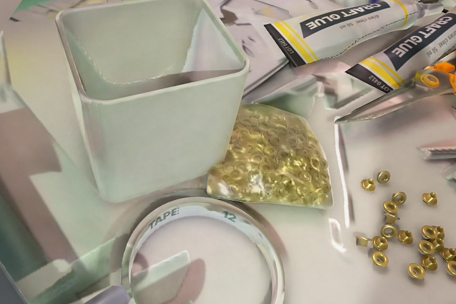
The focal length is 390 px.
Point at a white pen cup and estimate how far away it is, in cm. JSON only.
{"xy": [167, 67], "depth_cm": 26.6}
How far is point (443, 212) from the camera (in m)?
0.24
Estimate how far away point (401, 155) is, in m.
0.26
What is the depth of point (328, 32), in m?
0.32
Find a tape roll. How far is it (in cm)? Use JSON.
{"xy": [130, 250], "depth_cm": 19.5}
